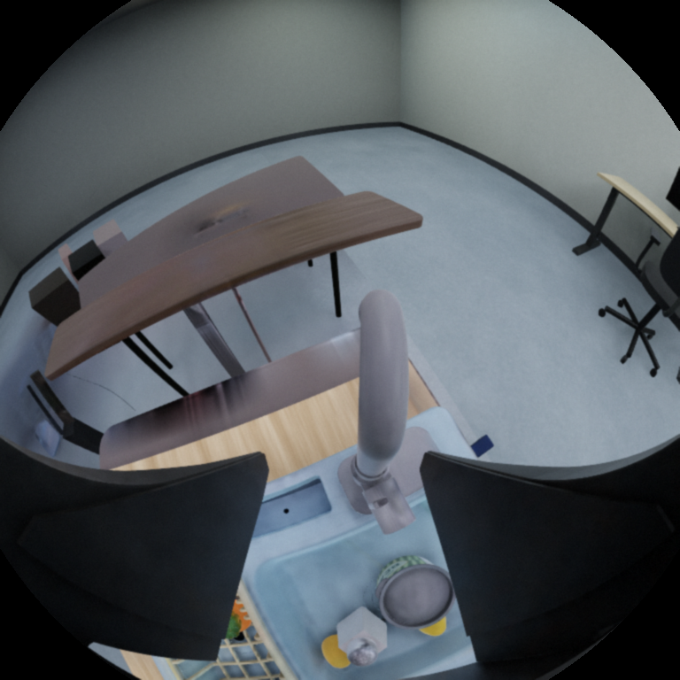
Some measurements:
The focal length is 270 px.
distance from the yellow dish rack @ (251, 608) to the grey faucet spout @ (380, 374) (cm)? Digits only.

23.2

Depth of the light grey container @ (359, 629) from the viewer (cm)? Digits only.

13.8

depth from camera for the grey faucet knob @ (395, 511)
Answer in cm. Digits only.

15.5

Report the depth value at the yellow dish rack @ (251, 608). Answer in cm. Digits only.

14.0

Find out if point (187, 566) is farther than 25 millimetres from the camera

yes

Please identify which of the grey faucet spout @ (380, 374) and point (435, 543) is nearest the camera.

grey faucet spout @ (380, 374)

